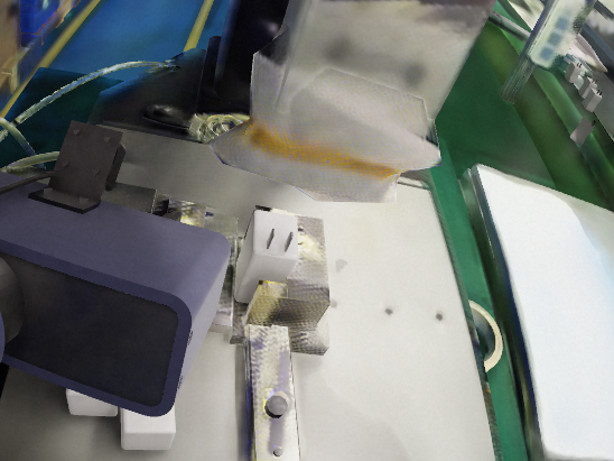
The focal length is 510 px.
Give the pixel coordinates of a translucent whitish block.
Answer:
[364, 43]

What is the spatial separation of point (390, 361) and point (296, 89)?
0.261 m

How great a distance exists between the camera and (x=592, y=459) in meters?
0.513

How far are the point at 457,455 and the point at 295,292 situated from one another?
0.191 meters

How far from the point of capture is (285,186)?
1.689 feet

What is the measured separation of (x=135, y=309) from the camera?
0.490ft

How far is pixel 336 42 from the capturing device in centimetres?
22.1

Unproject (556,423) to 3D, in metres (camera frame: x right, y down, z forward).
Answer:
(0.300, 0.229, 0.534)

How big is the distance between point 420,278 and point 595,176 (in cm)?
93.9

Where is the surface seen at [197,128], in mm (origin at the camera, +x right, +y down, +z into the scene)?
(-121, -113, 552)

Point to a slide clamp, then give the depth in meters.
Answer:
(273, 434), 0.325 meters

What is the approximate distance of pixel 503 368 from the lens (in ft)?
1.868

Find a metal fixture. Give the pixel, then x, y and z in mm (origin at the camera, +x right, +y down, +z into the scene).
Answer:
[291, 304], at (-10, 52, 361)

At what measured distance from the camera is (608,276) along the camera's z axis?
75.9 centimetres

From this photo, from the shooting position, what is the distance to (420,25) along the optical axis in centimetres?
21.6

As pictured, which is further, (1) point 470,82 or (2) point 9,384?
(1) point 470,82

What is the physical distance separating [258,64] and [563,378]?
21.89 inches

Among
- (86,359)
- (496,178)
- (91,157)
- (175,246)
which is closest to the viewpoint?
(86,359)

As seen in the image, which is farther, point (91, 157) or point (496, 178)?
point (496, 178)

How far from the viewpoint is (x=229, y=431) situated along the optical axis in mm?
335
